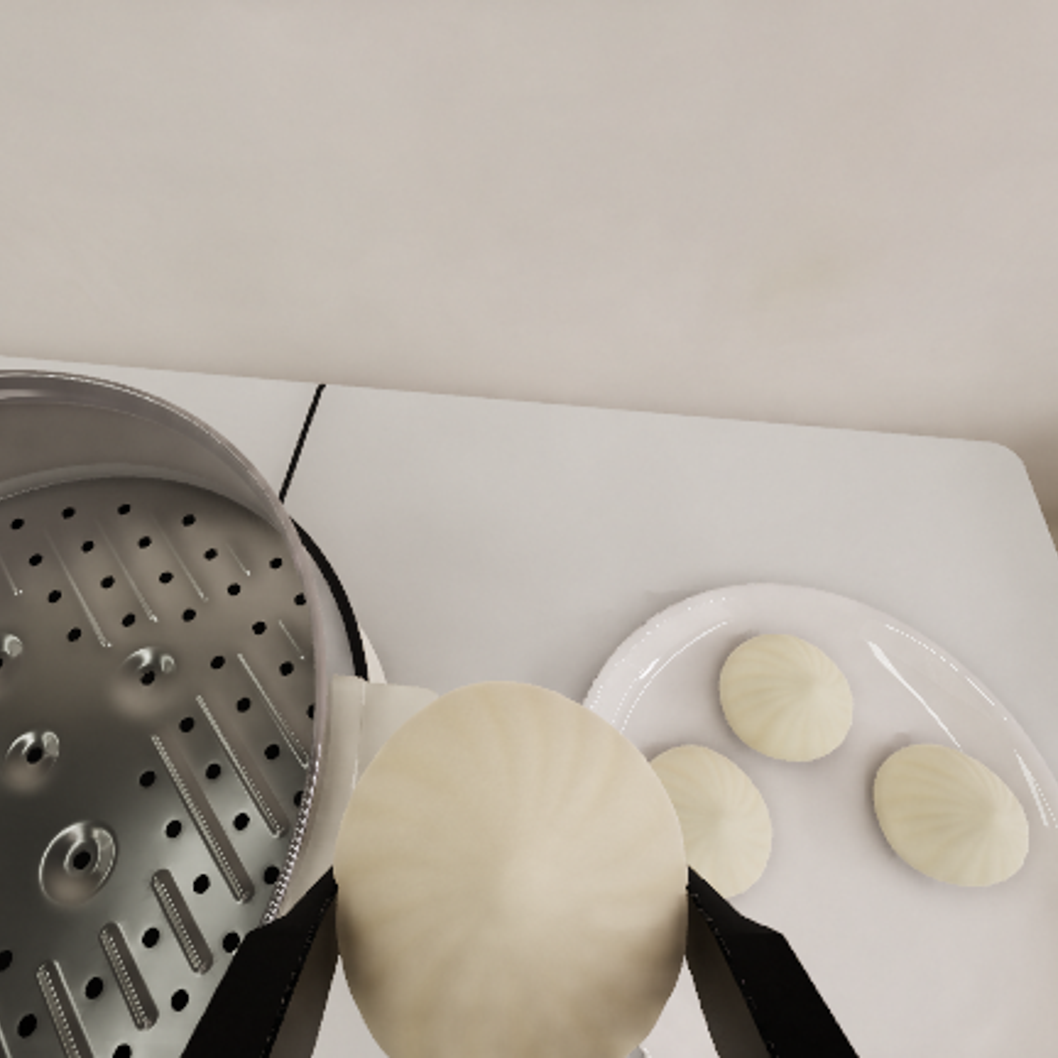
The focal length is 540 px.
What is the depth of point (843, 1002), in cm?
31.2
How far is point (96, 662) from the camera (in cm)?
25.9
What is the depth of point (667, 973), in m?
0.106
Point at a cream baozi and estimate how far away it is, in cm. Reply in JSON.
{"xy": [517, 853], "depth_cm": 9.7}
